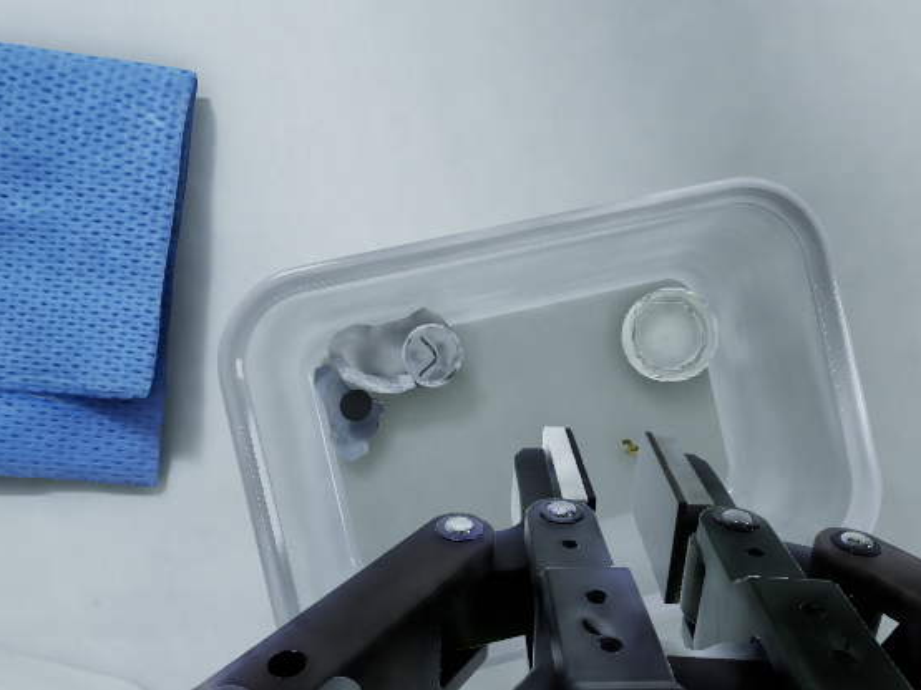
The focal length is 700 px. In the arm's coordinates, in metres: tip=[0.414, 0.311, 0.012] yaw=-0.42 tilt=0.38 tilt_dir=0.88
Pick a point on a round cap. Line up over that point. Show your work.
Round cap: pixel (667, 347)
Where the gripper would land: (537, 447)
Gap right in the picture: about 0.045 m
Gap up in the picture: about 0.037 m
Picture right, in the arm's axes = (cos(yaw), sin(yaw)) = (cos(-0.42), sin(-0.42)) = (0.913, -0.408)
Picture up, in the arm's axes = (-sin(yaw), cos(yaw)) = (0.408, 0.913)
Move = gap right * picture right + gap up * picture up = 0.045 * (0.913, -0.408) + 0.037 * (0.408, 0.913) = (0.056, 0.015) m
Goal = tip + move = (0.414, 0.311) + (0.056, 0.015) = (0.470, 0.326) m
Distance to move = sqrt(0.056^2 + 0.015^2) = 0.058 m
Lined up before the move (within 0.02 m)? 0.058 >= 0.02, so no
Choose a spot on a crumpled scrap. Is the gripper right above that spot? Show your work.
Crumpled scrap: pixel (430, 345)
Where the gripper would land: (537, 447)
Gap right in the picture: about -0.039 m
Gap up in the picture: about 0.033 m
Picture right, in the arm's axes = (cos(yaw), sin(yaw)) = (cos(-0.42), sin(-0.42)) = (0.913, -0.408)
Picture up, in the arm's axes = (-sin(yaw), cos(yaw)) = (0.408, 0.913)
Move = gap right * picture right + gap up * picture up = -0.039 * (0.913, -0.408) + 0.033 * (0.408, 0.913) = (-0.022, 0.046) m
Goal = tip + move = (0.414, 0.311) + (-0.022, 0.046) = (0.392, 0.357) m
Distance to move = sqrt((-0.022)^2 + 0.046^2) = 0.051 m
Lined up (within 0.02 m)? 0.051 >= 0.02, so no
